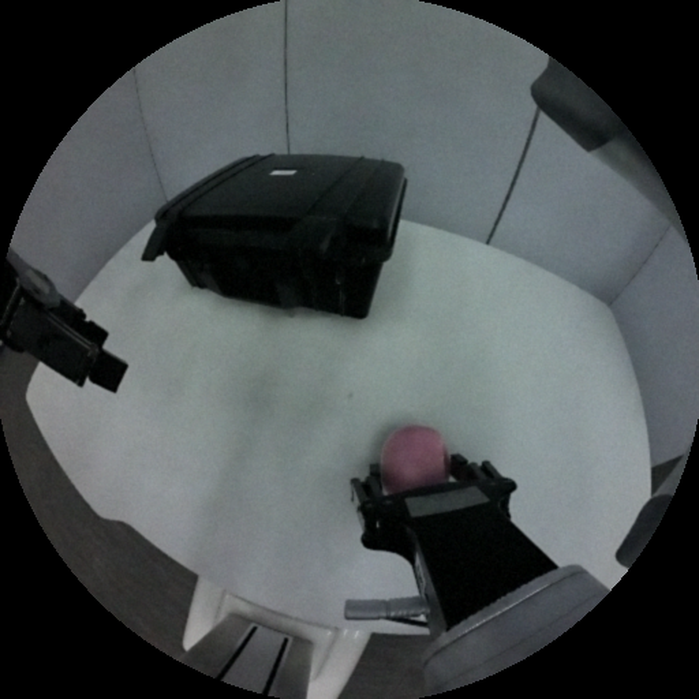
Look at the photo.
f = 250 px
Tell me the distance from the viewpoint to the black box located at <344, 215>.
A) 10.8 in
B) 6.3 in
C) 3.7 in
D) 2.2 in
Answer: B
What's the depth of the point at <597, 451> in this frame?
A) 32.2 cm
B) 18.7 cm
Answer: B
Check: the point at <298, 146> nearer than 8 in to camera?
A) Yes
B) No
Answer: B
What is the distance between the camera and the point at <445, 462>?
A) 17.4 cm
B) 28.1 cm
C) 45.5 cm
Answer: A
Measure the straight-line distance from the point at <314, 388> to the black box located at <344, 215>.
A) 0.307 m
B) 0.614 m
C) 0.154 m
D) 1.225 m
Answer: C
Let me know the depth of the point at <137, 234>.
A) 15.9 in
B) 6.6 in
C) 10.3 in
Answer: A
